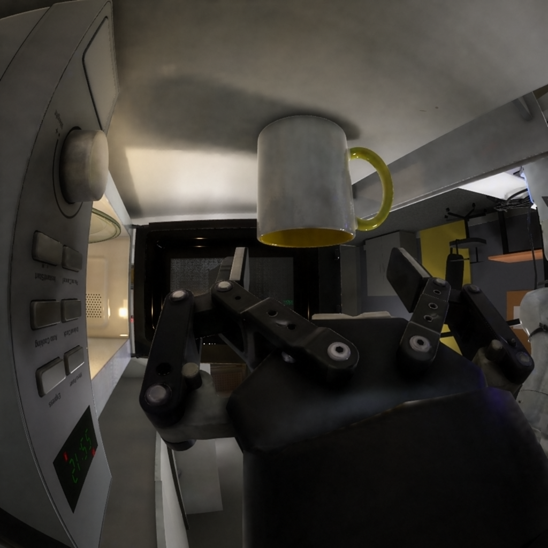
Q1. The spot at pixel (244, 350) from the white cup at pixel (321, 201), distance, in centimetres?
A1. 12.4 cm.

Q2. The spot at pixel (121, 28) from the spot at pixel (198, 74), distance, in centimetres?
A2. 6.2 cm.

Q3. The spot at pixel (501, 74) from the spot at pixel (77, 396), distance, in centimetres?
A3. 30.8 cm.

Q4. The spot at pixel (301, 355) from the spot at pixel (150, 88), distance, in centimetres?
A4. 19.4 cm.

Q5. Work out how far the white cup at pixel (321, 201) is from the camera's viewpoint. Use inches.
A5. 7.3 in.

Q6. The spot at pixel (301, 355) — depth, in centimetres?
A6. 7.3 cm.

